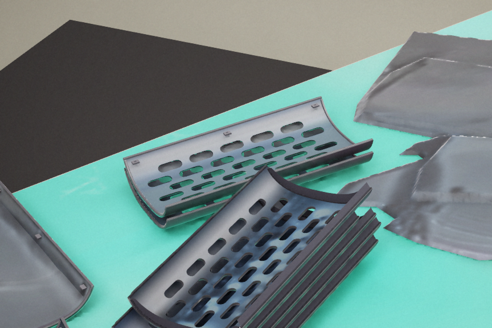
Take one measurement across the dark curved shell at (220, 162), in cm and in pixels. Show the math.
Physical span ≈ 18.1 cm
Edges: (135, 189), (336, 127)
Span in pixels = √((336 - 135)² + (189 - 127)²) = 210 px
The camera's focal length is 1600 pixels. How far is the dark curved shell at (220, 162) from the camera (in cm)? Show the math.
Distance = focal length · physical span / span in pixels = 1600 · 18.1 / 210 = 137.9 cm
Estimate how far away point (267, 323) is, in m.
1.064
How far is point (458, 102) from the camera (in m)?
1.382
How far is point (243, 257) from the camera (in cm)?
116.5
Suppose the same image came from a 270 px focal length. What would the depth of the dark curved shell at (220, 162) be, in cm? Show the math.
Distance = focal length · physical span / span in pixels = 270 · 18.1 / 210 = 23.3 cm
